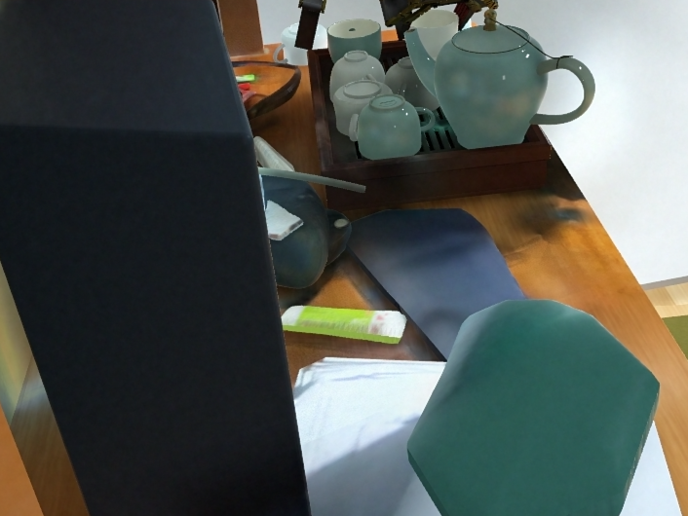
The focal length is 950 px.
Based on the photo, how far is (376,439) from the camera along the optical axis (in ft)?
2.15

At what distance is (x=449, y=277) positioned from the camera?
794 millimetres

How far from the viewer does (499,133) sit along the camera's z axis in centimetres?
90.0

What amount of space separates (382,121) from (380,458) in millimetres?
378

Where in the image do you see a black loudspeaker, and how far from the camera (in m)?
[156,318], 0.481 m

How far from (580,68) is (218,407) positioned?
0.51 meters

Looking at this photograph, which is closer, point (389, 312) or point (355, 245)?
point (389, 312)

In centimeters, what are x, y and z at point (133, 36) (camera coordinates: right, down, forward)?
(-11.6, -12.2, 52.5)

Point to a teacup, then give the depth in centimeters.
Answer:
(401, 132), 91.1 centimeters

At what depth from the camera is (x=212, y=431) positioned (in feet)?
1.70

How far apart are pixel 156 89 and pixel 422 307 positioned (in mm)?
362

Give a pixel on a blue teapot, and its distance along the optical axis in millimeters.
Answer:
[502, 111], 876 millimeters

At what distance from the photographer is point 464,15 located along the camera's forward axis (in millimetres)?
1085

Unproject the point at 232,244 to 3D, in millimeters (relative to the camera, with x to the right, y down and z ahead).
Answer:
(-52, -6, 442)

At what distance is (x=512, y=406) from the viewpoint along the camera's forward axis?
0.60m

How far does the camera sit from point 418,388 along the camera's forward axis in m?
0.69

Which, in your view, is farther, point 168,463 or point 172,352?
point 168,463

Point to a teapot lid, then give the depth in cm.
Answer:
(491, 36), 87.6 cm

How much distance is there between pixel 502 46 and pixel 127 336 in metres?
0.51

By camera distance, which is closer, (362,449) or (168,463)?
(168,463)

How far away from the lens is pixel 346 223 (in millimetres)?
867
